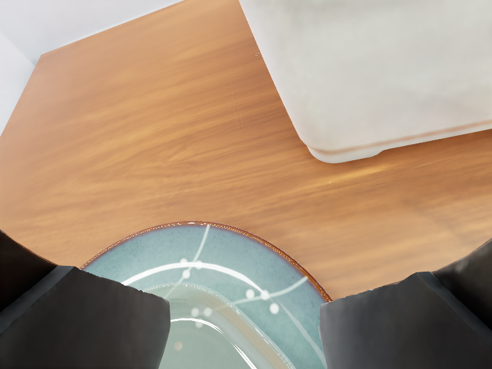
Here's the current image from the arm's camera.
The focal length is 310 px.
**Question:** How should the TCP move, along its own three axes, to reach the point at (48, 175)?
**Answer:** Left: 234 mm / down: 27 mm / forward: 267 mm

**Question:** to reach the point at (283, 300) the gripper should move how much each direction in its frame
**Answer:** Right: 20 mm / down: 42 mm / forward: 55 mm

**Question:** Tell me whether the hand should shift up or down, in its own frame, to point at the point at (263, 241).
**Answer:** Down

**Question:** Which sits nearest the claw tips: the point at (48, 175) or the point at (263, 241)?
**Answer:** The point at (263, 241)

